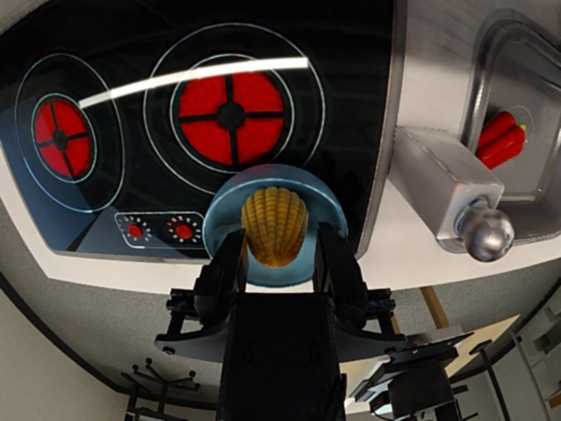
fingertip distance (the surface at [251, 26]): 11.6 cm.
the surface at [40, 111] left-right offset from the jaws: Left 16.2 cm.
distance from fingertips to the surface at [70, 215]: 17.2 cm.
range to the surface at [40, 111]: 11.4 cm.
